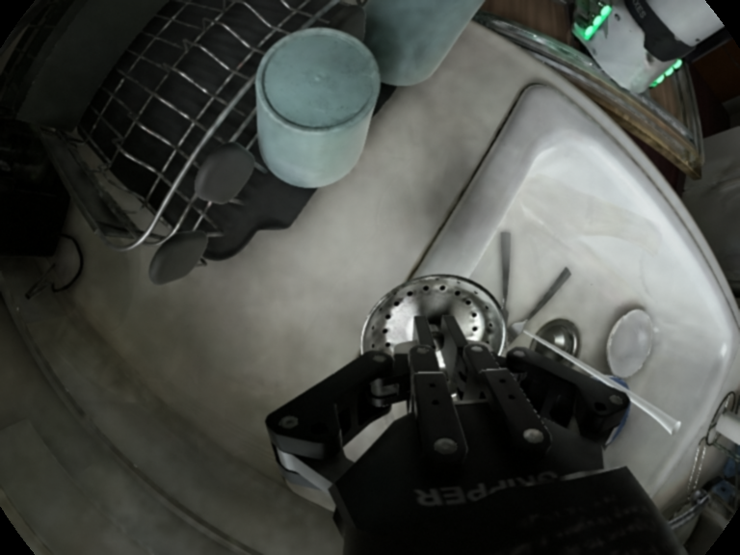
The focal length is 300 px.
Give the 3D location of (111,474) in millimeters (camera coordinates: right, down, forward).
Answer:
(-272, 208, 181)

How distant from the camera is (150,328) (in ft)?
0.949

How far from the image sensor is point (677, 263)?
256mm

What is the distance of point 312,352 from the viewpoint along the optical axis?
0.279m

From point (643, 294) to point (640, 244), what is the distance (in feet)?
0.571

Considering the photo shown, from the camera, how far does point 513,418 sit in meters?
0.074

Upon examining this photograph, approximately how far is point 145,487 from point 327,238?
13.27 inches

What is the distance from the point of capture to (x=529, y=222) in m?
0.438

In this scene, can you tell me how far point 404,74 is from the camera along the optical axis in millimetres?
208

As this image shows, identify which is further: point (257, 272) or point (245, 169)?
point (257, 272)

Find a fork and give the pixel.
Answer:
[507, 254]

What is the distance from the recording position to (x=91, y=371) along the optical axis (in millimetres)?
254

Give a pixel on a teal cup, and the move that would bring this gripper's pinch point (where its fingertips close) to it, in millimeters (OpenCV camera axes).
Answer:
(330, 66), offset (-53, -124, -59)

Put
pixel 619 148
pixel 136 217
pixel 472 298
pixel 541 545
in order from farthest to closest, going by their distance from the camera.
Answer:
pixel 136 217, pixel 619 148, pixel 472 298, pixel 541 545

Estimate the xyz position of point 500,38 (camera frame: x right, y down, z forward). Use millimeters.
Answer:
(155, -285, 253)

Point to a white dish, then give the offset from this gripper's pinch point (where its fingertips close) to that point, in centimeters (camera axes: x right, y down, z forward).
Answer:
[637,340], offset (50.9, 9.7, 26.2)

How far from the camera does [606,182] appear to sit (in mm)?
263

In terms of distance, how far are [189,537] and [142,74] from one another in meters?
0.547

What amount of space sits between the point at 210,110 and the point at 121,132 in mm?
145

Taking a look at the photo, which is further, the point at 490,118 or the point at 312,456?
the point at 490,118
